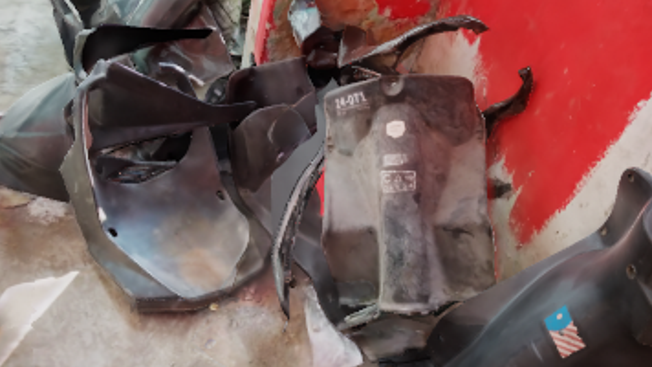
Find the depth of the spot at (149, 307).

113 cm.

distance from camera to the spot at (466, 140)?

116 cm.

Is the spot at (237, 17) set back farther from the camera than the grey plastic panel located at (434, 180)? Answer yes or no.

Yes.

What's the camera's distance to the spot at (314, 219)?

127 cm.

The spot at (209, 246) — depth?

124 cm.

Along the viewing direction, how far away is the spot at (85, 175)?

115 cm.

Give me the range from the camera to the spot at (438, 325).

115 cm.

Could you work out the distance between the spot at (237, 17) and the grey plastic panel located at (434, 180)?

70 cm.

